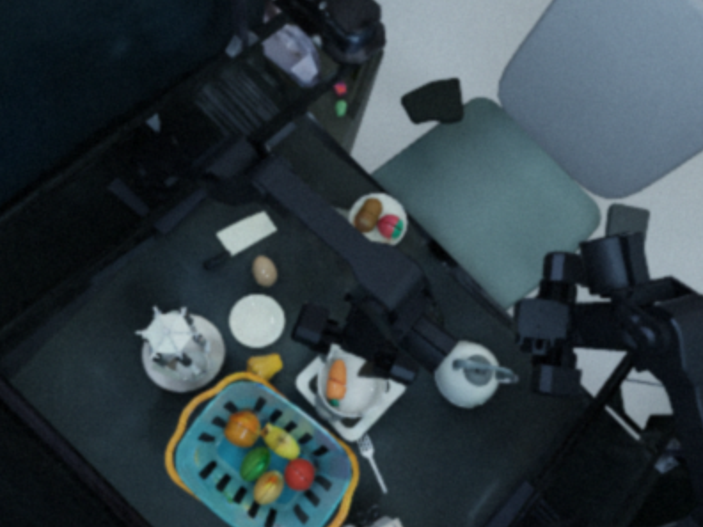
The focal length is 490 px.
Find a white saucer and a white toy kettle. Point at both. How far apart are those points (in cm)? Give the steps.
White saucer: at (247, 323), depth: about 89.6 cm
White toy kettle: at (453, 362), depth: about 86.4 cm
Offset across the image: about 37.7 cm
Depth offset = 89.6 - 86.4 = 3.2 cm
Distance = sqrt(offset across the image^2 + depth offset^2) = sqrt(37.7^2 + 3.2^2) = 37.8 cm
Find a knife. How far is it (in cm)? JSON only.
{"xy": [235, 238], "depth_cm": 92.6}
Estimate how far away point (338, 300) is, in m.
0.939
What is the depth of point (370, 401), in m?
0.862
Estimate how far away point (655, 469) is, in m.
0.954
